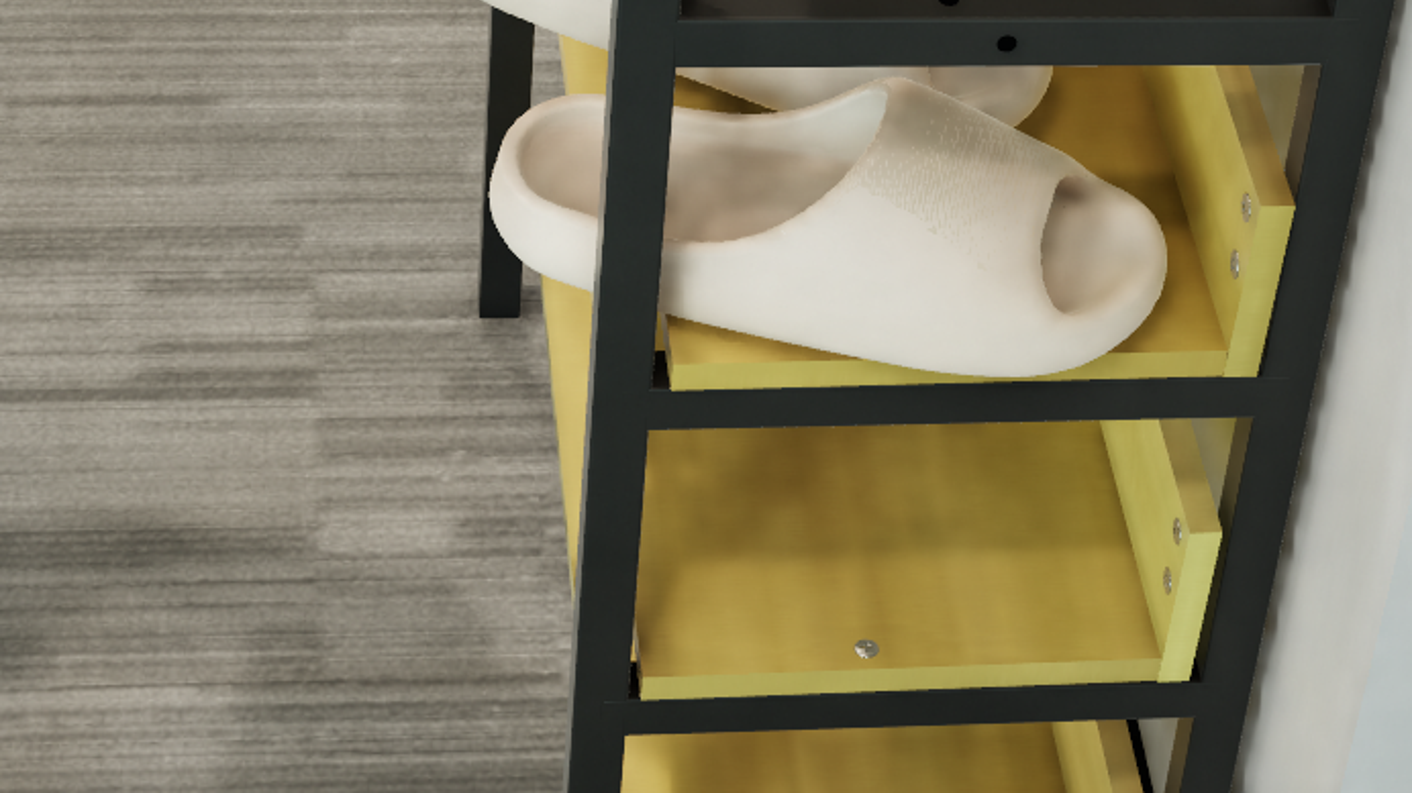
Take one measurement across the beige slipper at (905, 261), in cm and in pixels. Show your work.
Physical size ≈ 11.4 cm
Edges: (885, 362), (939, 92)
Apparent size = √((939 - 885)² + (362 - 92)²) = 275 px
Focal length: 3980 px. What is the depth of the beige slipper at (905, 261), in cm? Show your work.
Distance = focal length × physical size / apparent size = 3980 × 11.4 / 275 = 165.0 cm
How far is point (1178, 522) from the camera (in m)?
1.720
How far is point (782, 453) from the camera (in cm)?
184.0
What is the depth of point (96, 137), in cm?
243.3
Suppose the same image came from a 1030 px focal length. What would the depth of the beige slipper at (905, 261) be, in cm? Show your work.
Distance = focal length × physical size / apparent size = 1030 × 11.4 / 275 = 42.7 cm
